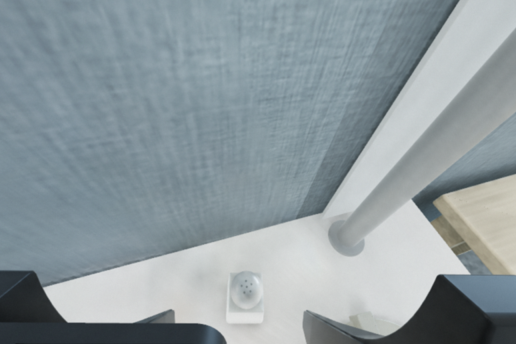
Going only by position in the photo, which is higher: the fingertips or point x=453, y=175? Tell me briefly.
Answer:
Point x=453, y=175 is higher in the photo.
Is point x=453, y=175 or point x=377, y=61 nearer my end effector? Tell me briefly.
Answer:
Nearer: point x=377, y=61
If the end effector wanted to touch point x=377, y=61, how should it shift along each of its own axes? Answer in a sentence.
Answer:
Go 7.5 cm to the right, 14.4 cm up and 2.2 cm forward.
